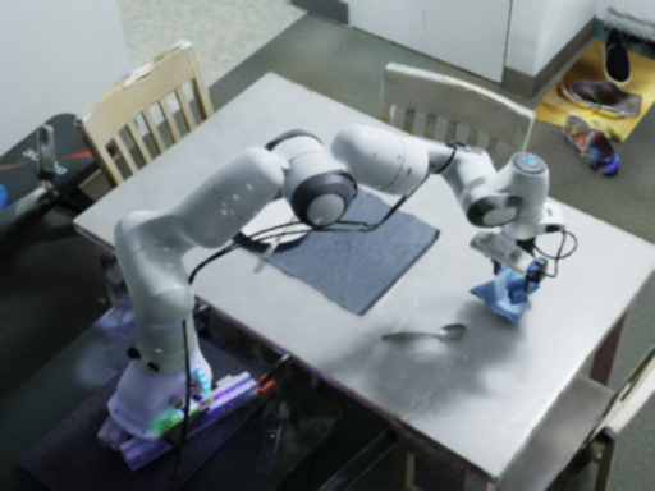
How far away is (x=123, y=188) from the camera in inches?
101.60

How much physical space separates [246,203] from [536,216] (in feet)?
2.057

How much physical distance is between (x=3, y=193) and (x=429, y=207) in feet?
4.249

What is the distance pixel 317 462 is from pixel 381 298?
77.9 centimetres

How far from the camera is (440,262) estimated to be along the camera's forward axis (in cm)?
236.5

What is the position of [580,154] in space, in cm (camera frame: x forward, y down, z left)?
(374.4, -33.7, -93.0)

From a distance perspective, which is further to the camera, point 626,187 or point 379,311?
point 626,187

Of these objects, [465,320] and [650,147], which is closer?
[465,320]

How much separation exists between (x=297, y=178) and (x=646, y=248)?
39.56 inches

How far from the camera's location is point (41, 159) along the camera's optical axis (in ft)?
7.035

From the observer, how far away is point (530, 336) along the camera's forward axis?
2203 mm

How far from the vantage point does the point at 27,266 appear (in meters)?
3.451

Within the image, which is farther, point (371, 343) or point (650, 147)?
point (650, 147)

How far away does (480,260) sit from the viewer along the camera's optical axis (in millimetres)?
2367

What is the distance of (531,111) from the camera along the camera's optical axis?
2.547m

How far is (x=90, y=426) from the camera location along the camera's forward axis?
2.091 meters

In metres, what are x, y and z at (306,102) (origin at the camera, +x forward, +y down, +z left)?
(2.804, -0.393, 0.058)

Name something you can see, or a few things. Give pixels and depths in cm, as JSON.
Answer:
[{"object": "chair", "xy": [157, 78], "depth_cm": 273.7}, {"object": "shoe", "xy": [601, 92], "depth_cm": 388.6}, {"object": "spoon", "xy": [452, 333], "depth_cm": 221.1}]
